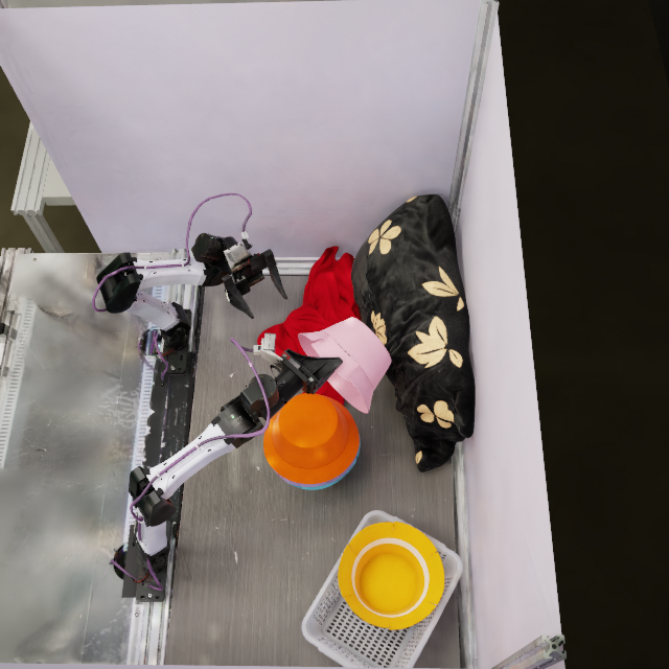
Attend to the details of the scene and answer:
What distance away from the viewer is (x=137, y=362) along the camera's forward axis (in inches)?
92.71

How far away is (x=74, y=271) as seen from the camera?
8.188 ft

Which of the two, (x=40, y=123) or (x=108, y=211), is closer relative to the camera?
(x=40, y=123)

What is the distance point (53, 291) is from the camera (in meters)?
2.467

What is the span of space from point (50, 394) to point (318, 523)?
0.824 metres

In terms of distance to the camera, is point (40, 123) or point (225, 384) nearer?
point (40, 123)

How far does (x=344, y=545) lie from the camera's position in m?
2.114

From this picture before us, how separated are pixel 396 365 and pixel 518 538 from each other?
28.88 inches

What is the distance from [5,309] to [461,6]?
60.67 inches

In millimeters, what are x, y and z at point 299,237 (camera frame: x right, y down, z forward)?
(-103, -283, 2467)

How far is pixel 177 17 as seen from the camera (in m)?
1.726

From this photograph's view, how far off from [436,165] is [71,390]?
116.0cm

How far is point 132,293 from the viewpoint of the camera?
200.8cm

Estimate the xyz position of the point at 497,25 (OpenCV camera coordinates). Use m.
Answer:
(0.321, -0.611, 1.665)

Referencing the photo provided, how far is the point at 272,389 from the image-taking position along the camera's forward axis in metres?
1.703

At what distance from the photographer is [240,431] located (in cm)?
173.7

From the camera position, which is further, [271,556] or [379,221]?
[379,221]
